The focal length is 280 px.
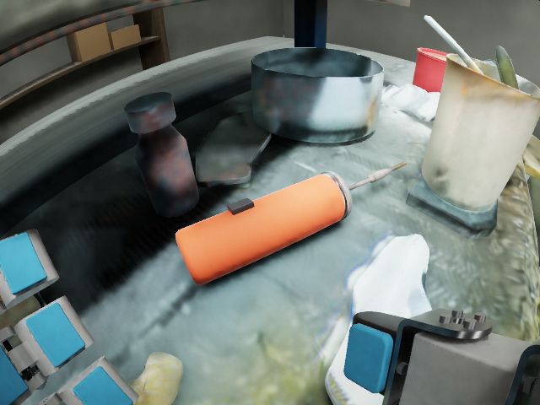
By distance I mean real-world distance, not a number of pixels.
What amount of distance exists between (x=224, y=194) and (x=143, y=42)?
1.773 meters

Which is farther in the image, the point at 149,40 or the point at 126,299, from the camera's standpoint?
the point at 149,40

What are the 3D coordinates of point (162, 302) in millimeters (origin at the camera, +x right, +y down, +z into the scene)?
(-69, 65, 161)

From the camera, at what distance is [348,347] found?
8.4 cm

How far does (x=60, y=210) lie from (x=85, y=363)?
0.568 feet

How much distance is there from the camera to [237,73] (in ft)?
1.690

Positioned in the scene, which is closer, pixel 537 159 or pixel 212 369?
pixel 212 369

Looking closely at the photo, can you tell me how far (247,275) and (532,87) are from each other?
28.8cm

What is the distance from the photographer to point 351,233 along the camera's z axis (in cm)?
20.0

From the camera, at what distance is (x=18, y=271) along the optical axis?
0.243 feet

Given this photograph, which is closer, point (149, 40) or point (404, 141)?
point (404, 141)

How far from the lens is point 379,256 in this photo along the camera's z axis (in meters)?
0.176

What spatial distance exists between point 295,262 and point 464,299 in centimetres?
12.4

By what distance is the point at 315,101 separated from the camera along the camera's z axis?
0.255 meters

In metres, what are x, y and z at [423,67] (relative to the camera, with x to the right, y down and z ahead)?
(0.241, -0.211, 0.349)

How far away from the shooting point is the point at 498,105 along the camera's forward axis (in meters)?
0.130

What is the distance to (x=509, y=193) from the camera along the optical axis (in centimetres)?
21.6
